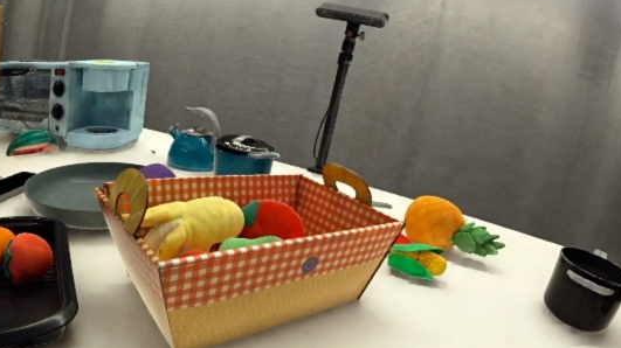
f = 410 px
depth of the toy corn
Depth: 51.9 cm.
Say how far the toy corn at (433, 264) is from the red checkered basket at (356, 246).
They're about 17.6 cm apart.
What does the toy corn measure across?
About 4.4 cm.
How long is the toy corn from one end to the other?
About 7.8 cm, I think.
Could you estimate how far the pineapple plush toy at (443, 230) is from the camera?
Roughly 61.2 cm from the viewpoint.
